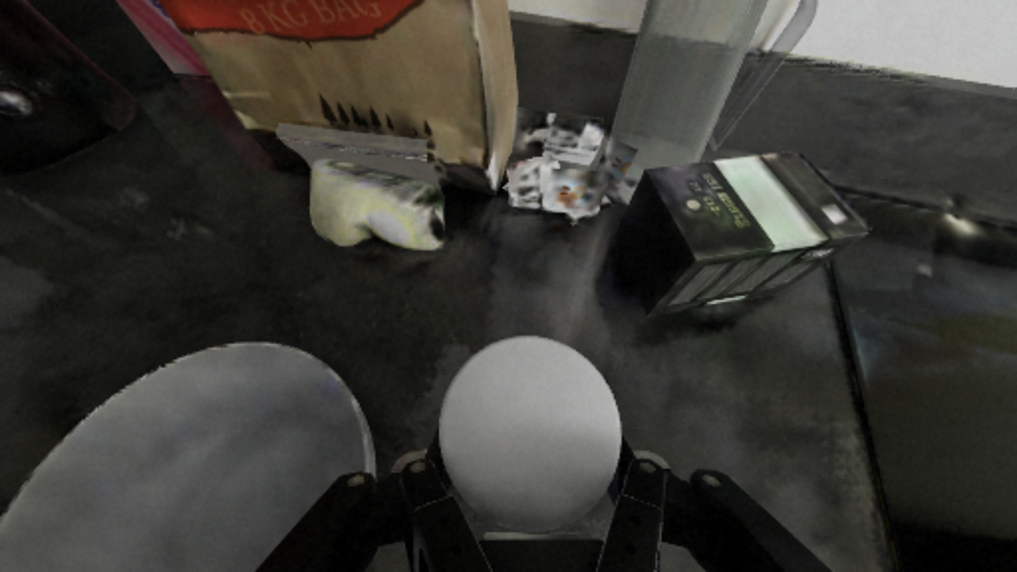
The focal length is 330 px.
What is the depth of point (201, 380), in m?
0.211
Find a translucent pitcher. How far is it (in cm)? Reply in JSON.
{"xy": [674, 58], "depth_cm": 26.1}
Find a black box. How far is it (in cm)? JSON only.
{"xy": [722, 255], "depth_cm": 21.6}
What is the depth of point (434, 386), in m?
0.256
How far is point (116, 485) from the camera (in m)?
0.193
